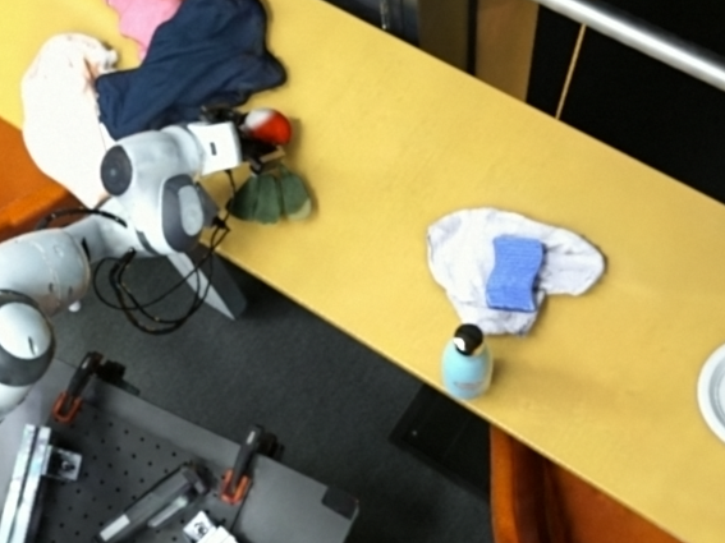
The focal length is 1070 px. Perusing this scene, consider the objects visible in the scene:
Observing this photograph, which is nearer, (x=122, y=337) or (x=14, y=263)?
(x=14, y=263)

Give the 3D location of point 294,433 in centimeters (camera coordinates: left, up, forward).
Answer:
(15.1, -36.0, 237.0)

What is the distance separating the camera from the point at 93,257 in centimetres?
150.5

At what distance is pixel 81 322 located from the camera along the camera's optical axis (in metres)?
2.489

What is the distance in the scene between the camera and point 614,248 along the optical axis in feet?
5.465

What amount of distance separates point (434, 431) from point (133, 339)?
72.0cm

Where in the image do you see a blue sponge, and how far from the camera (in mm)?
(509, 256), 1629 mm

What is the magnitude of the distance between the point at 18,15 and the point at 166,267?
79.0cm

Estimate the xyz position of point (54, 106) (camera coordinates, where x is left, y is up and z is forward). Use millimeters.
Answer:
(519, 279, 1773)

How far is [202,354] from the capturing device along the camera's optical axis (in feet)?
8.010

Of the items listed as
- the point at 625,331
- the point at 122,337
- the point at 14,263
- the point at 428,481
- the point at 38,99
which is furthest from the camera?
the point at 122,337

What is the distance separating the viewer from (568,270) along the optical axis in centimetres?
163.8

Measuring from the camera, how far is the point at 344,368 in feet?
7.894

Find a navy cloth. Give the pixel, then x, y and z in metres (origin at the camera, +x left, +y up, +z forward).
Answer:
(206, 33), at (0.258, 0.392, 1.765)

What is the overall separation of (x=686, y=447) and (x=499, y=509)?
277 millimetres

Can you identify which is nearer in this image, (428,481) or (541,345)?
(541,345)

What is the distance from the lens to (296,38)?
1.819 meters

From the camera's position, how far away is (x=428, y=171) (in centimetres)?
172.7

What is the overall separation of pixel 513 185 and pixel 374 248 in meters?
0.234

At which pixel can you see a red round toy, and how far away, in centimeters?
[257, 201], 169.7 centimeters
